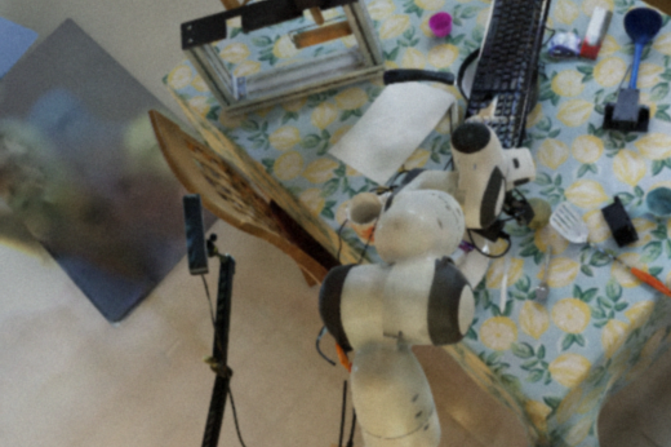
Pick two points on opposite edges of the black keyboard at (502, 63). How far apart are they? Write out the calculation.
Physical span ~ 14.0 cm
Edge pixels: (479, 58), (536, 72)
Apparent span = sqrt((536 - 479)**2 + (72 - 58)**2) = 59 px
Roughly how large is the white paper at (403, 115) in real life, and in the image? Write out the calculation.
Physical span ~ 27.4 cm
Edge pixels: (354, 169), (431, 86)
Apparent span = sqrt((431 - 354)**2 + (169 - 86)**2) = 113 px
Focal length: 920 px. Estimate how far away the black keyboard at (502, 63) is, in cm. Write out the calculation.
Depth = focal length * physical span / apparent span = 920 * 14.0 / 59 = 218.3 cm
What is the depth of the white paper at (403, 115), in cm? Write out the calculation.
Depth = focal length * physical span / apparent span = 920 * 27.4 / 113 = 223.1 cm
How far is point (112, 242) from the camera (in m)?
3.17
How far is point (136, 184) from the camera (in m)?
3.26
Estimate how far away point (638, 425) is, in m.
2.49
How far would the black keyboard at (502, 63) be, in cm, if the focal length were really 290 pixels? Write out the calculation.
Depth = focal length * physical span / apparent span = 290 * 14.0 / 59 = 68.8 cm
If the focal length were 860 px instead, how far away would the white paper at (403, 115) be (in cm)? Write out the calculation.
Depth = focal length * physical span / apparent span = 860 * 27.4 / 113 = 208.5 cm
